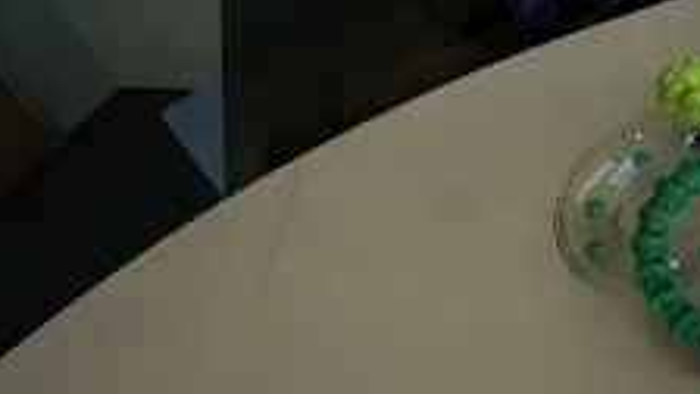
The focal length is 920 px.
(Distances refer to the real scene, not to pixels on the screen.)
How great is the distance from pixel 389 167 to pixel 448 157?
3.1 centimetres

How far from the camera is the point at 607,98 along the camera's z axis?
0.37 m

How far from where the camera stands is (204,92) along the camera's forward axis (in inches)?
49.94

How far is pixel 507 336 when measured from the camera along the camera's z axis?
0.30 meters

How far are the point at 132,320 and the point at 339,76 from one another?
254 millimetres

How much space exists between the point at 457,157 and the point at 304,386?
120 millimetres

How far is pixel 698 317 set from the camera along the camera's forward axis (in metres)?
0.24

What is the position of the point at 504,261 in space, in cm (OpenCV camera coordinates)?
(5.6, 2.3, 32.6)

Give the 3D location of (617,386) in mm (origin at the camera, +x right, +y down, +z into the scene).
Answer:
(78, 55, 263)

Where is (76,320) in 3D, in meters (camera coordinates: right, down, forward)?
(-0.131, 0.059, 0.447)

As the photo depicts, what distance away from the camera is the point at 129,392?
0.38 meters

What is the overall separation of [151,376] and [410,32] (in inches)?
12.54

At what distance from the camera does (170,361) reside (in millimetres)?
384

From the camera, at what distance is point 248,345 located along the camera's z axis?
14.37 inches

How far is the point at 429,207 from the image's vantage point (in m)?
0.37

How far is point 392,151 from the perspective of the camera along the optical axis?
418mm
